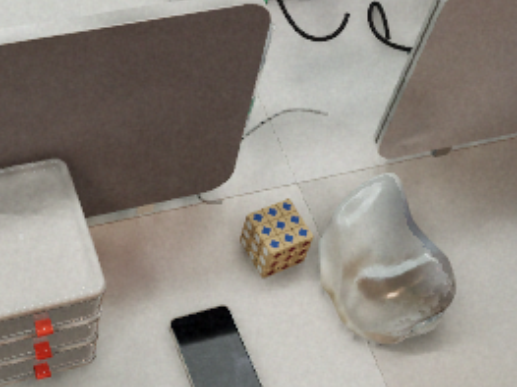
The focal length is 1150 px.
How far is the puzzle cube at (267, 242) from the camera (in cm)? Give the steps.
Physical size ≈ 8.0 cm
Opposite edges: (247, 255), (304, 220)
Size in pixels = √((304 - 247)² + (255 - 220)²) = 67 px
Distance from the camera = focal length · physical size / size in pixels = 1150 · 8.0 / 67 = 137.3 cm
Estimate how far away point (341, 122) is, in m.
1.50
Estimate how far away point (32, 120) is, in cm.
115.3
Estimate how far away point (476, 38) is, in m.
1.27
